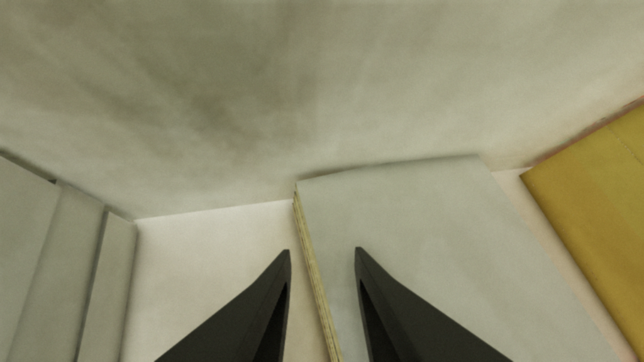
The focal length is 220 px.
### Distance from camera to pixel [366, 261]: does it exceed 200 mm? Answer yes or no.
No

### What's the z-distance of pixel [360, 195] from the camera?
158 mm

### Pixel [117, 219] vs pixel [9, 260]: how much deeper into the scene is the first?
63 mm

### I want the depth gap: how far behind pixel [244, 303] is pixel [26, 223]?
30 mm

### Estimate the camera's range to pixel [634, 293].
179 mm

